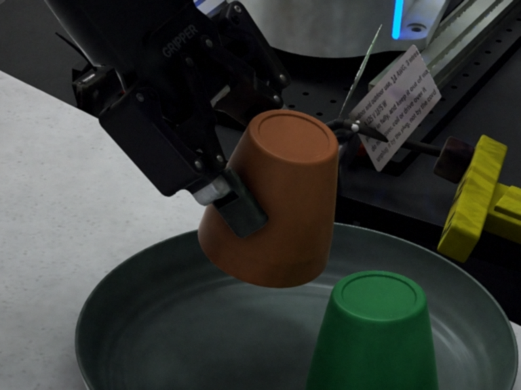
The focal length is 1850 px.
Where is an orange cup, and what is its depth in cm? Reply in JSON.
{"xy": [296, 232], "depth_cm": 102.2}
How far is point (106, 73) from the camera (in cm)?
145.7
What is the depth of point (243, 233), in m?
1.020
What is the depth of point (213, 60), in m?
1.034
